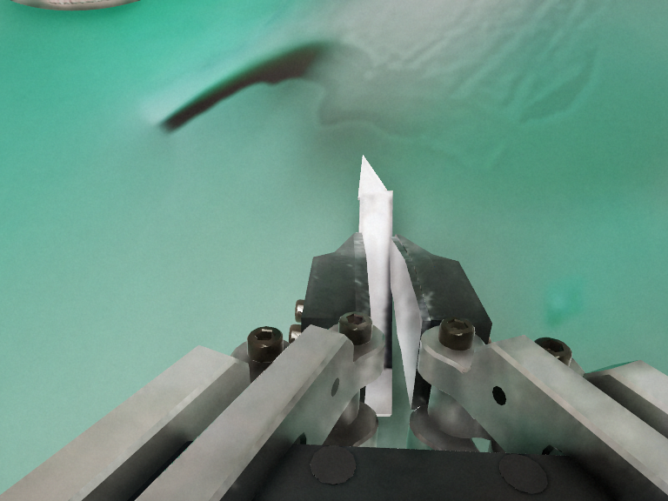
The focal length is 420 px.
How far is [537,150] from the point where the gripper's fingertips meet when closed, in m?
0.11

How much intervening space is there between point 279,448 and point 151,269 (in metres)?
0.14

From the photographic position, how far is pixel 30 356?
0.15 metres

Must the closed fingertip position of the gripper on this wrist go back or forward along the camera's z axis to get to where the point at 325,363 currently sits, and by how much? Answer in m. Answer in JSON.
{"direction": "back", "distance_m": 0.086}

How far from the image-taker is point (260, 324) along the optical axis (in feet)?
0.52

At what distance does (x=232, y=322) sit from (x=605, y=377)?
130mm

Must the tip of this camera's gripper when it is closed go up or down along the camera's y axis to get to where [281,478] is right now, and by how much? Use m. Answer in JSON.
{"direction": "down", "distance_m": 0.025}

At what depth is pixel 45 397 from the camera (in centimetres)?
14.6

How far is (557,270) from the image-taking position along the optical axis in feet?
0.55

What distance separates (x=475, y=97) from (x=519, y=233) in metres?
0.08

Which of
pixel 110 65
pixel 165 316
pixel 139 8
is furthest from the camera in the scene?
pixel 139 8

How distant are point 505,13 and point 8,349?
0.29 m

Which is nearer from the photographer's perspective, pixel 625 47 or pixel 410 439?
pixel 410 439

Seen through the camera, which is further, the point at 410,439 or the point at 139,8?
the point at 139,8

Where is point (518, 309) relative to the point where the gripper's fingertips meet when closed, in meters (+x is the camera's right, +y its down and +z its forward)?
(0.058, 0.026, 0.026)

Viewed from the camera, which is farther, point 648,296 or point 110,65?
point 110,65

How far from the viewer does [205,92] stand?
0.690ft

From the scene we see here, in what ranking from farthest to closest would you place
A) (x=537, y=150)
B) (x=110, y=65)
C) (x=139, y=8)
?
(x=139, y=8)
(x=110, y=65)
(x=537, y=150)

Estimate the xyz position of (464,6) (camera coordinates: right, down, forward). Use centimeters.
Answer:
(7.5, -14.0, 24.2)

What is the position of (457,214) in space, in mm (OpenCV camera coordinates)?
(53, -15, 180)

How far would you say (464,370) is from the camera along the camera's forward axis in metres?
0.06

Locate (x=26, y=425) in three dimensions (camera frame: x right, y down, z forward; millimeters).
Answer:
(-102, 58, 142)

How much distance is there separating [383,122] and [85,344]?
0.15 m

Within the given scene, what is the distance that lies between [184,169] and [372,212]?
99mm

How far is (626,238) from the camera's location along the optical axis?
6.87 inches

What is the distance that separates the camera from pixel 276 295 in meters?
0.16

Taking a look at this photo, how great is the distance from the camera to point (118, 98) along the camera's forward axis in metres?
0.21
